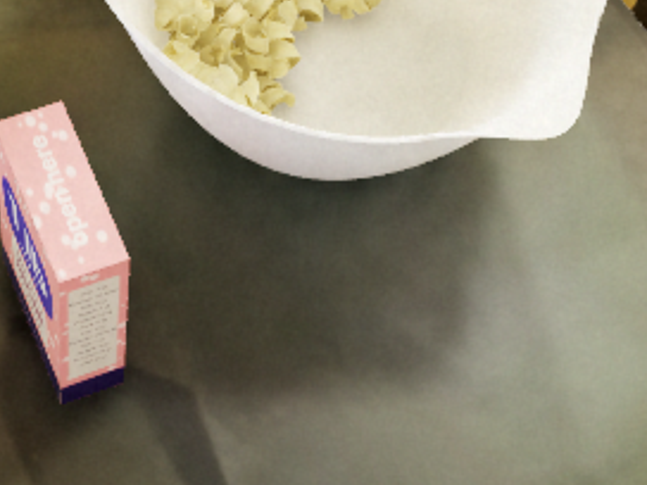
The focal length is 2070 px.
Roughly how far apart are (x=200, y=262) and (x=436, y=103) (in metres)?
0.174

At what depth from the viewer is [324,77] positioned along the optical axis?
124.2cm

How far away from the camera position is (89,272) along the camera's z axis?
998 mm

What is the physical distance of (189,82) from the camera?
1048 millimetres

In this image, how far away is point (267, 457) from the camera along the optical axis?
3.723 feet

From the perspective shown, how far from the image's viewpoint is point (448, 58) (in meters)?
1.248

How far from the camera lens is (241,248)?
119.0cm

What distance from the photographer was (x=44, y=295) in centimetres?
105.8

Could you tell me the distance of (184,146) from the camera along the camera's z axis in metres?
1.216

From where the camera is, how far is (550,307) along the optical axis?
3.916 ft

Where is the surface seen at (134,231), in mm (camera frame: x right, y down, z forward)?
(-109, -6, 1187)

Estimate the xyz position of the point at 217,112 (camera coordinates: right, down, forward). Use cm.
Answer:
(-5.5, -6.7, 107.5)

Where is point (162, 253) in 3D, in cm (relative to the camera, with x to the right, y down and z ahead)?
(-9.2, 0.6, 118.3)
